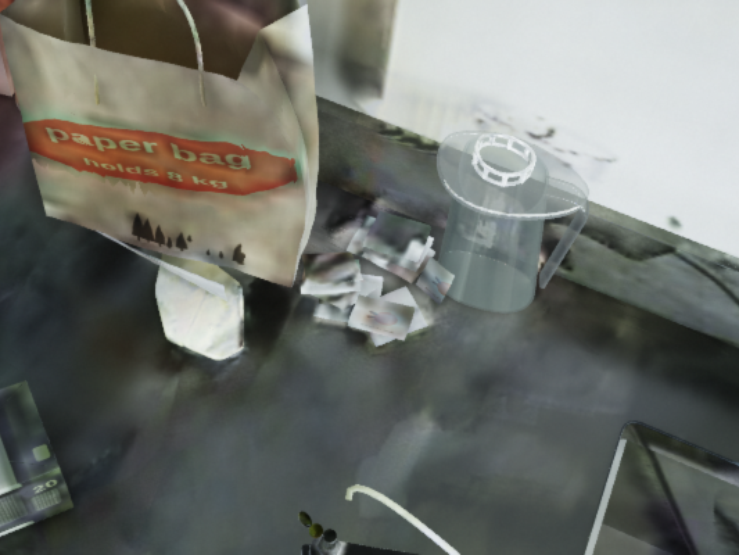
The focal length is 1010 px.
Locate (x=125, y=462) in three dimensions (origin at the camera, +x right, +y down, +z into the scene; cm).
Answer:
(-21.3, 16.2, 87.8)

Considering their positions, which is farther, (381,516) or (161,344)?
(161,344)

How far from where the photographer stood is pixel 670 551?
3.663ft

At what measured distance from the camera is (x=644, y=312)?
1.034 m

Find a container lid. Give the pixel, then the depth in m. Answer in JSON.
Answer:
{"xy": [465, 171], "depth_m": 0.877}

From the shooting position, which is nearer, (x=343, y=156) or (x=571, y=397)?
(x=571, y=397)

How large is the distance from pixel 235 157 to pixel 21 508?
0.329m

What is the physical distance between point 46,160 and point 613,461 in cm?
59.7

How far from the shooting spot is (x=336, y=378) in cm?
95.0

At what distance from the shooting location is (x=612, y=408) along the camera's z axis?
0.964 metres

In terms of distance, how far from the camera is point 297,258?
0.920 meters

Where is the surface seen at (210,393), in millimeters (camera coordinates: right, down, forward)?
(-147, 107, 926)

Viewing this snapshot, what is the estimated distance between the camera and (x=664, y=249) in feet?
3.148

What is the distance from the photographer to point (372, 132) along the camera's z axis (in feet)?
3.279

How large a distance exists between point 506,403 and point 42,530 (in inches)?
16.90

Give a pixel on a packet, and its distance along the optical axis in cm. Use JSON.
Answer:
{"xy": [329, 265], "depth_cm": 100.8}

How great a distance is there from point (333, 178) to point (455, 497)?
0.369m

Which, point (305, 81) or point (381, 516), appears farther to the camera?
point (381, 516)

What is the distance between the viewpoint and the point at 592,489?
0.914 metres
